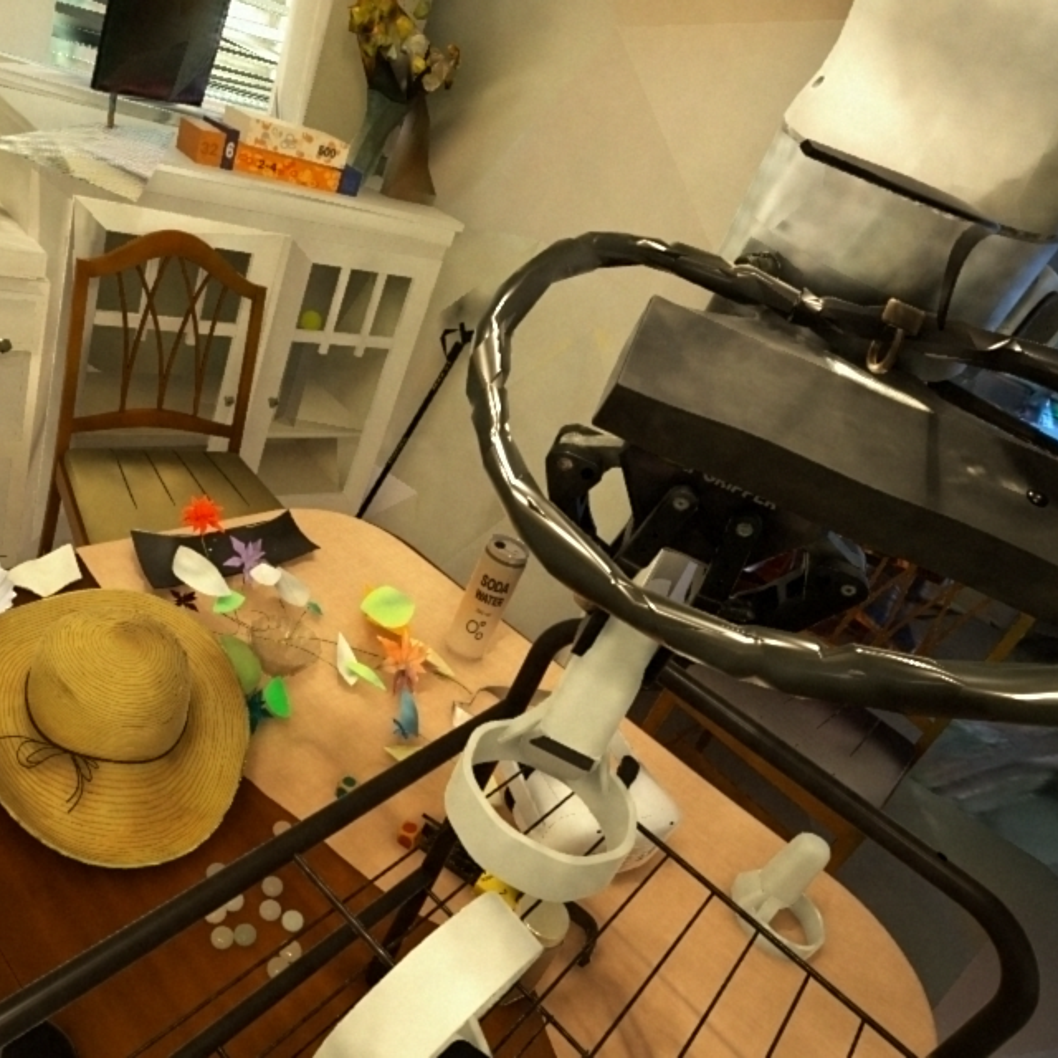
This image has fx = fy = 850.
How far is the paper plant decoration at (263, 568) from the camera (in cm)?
104.2
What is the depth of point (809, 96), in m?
0.247
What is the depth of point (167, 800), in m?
0.757
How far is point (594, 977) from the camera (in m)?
0.777
